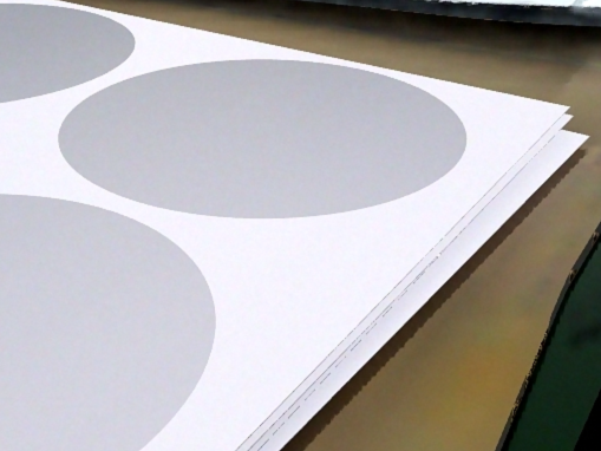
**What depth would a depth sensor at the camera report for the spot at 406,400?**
126 millimeters

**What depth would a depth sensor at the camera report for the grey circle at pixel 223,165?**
174 millimeters

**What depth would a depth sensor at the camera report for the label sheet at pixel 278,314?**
131 millimeters

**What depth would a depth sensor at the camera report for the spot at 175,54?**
232 millimeters

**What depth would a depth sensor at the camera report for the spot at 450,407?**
125 millimeters

